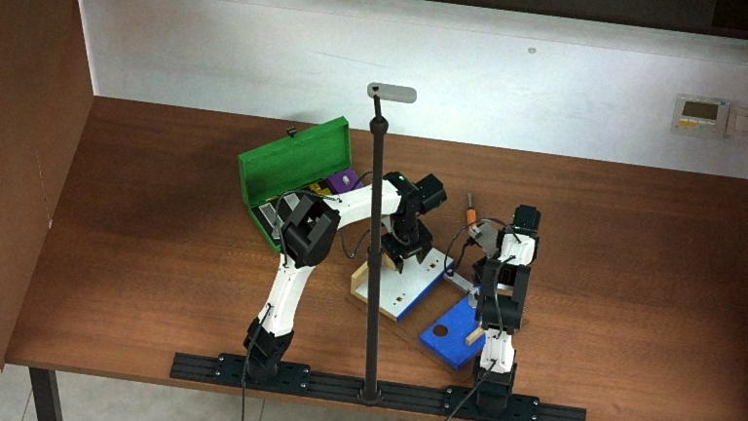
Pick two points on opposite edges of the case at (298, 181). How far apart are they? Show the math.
Actual size: about 27.7 cm
Endpoints: (248, 208), (350, 154)
Apparent size = sqrt((350 - 248)^2 + (208 - 154)^2) = 115 px
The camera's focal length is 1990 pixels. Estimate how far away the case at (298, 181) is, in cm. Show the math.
Distance = focal length * actual size / apparent size = 1990 * 27.7 / 115 = 479.3 cm
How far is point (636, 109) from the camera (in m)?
4.585
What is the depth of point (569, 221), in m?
4.597
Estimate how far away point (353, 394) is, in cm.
424.2
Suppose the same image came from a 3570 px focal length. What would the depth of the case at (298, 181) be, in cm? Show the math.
Distance = focal length * actual size / apparent size = 3570 * 27.7 / 115 = 859.9 cm
